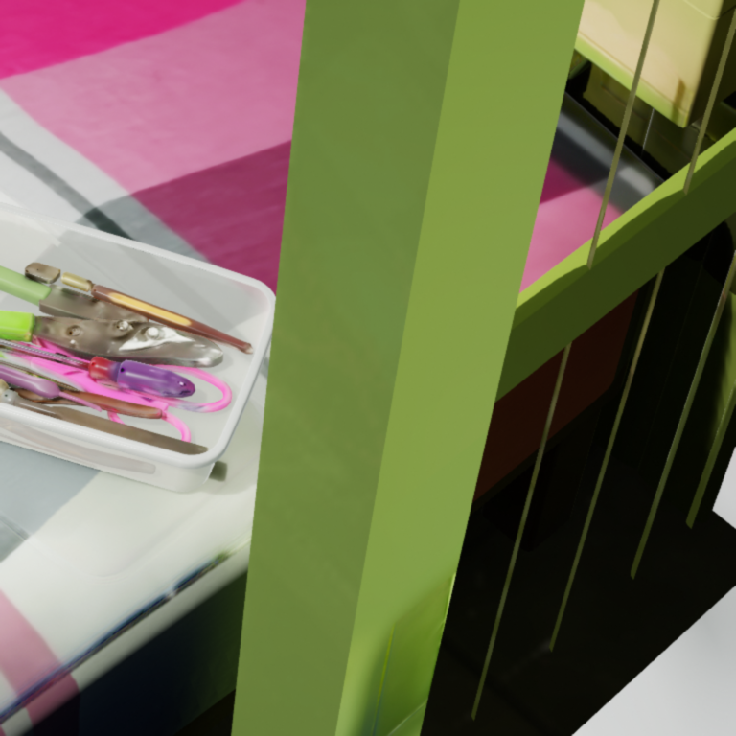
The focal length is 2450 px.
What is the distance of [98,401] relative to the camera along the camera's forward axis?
163.4cm

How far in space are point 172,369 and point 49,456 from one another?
107mm

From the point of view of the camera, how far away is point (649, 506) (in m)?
2.19

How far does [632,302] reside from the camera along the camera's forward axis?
6.036 ft

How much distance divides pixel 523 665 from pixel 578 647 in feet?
0.17

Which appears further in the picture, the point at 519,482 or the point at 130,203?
the point at 519,482

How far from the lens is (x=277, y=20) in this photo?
1.90 meters

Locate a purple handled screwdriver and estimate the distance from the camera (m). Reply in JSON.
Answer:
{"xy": [153, 378], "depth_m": 1.640}

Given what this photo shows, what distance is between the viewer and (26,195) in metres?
1.76

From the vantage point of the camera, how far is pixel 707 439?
2.10m

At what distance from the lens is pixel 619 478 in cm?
220.6

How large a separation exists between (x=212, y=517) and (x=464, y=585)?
0.55 m

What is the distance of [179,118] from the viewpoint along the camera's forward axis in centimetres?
182.4

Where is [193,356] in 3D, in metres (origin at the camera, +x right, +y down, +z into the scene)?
(-0.119, -0.008, 1.665)

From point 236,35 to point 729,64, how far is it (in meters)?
0.38

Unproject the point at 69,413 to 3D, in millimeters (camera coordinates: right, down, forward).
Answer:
(-195, 30, 1605)

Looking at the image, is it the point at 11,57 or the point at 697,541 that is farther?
the point at 697,541

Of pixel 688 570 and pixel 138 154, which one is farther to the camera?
pixel 688 570
